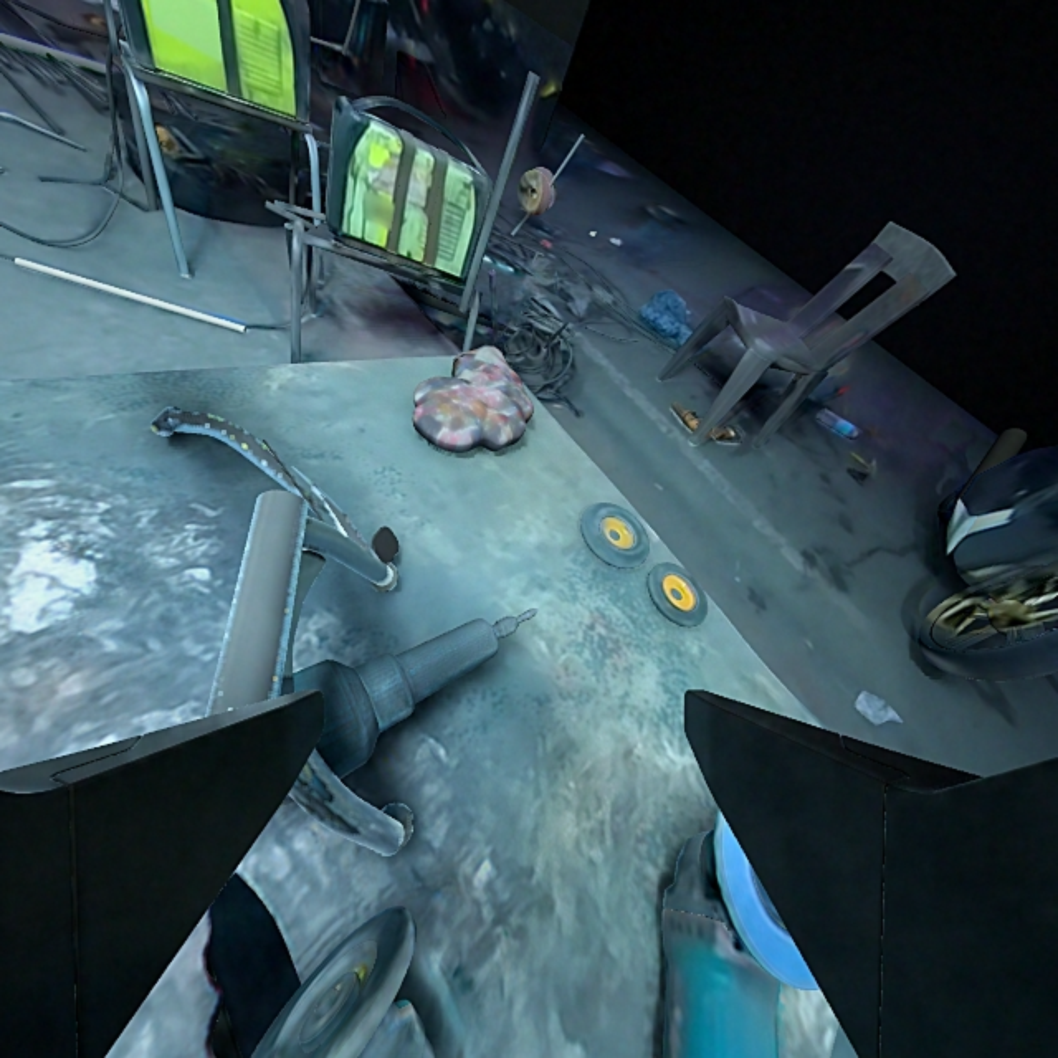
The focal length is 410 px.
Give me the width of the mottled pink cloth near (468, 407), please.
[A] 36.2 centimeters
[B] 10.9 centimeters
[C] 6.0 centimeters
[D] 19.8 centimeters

B

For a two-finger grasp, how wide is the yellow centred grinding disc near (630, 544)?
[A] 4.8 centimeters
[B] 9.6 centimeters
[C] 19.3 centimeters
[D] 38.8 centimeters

B

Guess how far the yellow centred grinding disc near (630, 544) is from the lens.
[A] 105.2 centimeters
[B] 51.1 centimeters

B

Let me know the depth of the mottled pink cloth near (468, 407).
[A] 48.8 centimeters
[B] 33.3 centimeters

A

